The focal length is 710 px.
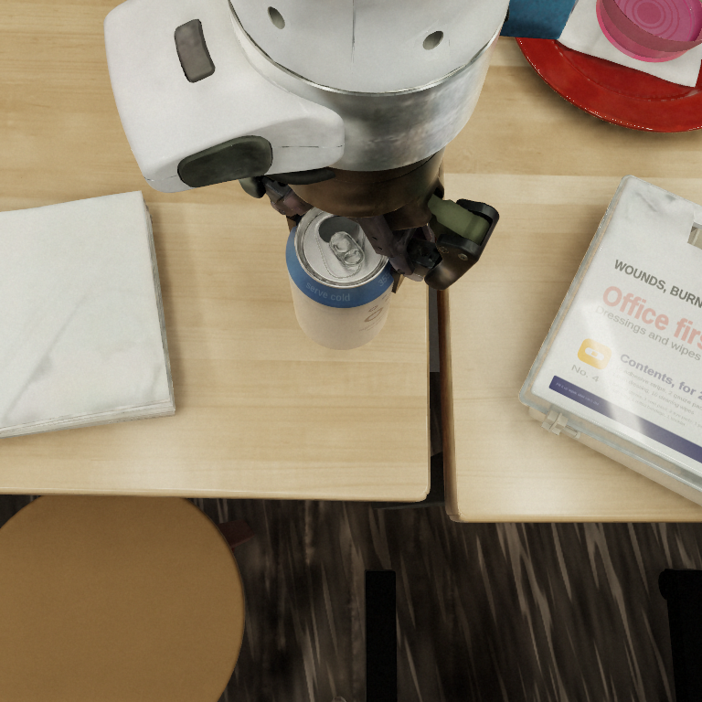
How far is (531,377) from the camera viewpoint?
1.718 ft

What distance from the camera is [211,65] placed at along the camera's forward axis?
22.4cm

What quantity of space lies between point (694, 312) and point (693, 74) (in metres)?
0.256

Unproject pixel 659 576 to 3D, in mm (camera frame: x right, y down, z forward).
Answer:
(626, 457, 1446)

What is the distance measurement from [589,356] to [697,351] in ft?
0.251

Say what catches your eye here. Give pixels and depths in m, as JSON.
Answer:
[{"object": "red plate", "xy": [559, 63], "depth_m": 0.615}]

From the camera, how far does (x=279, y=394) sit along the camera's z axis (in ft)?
1.823

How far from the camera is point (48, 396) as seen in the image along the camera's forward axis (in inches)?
19.96

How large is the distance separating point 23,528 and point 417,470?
532 mm

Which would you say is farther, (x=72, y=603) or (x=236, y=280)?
(x=72, y=603)

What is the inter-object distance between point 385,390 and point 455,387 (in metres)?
0.056

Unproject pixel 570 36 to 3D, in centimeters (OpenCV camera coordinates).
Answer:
(19.6, -28.0, 63.4)

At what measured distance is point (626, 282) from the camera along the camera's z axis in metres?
0.518

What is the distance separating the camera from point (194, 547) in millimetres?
838

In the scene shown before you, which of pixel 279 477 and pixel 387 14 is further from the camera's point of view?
pixel 279 477

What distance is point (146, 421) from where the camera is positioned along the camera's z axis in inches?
21.48

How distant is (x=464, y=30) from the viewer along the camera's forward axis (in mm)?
199

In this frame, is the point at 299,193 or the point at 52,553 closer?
the point at 299,193
